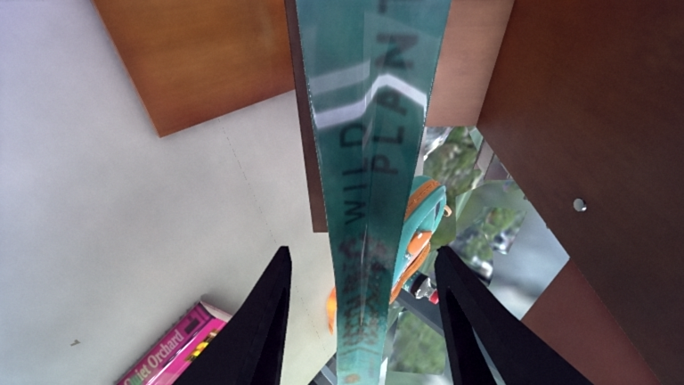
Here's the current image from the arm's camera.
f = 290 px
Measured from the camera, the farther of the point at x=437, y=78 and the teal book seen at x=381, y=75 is the point at x=437, y=78.
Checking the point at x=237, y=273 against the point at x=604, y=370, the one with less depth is the point at x=604, y=370.
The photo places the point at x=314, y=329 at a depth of 637 millimeters.
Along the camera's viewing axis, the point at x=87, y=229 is 241 millimeters out.
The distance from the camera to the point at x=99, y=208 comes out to 240 millimeters.
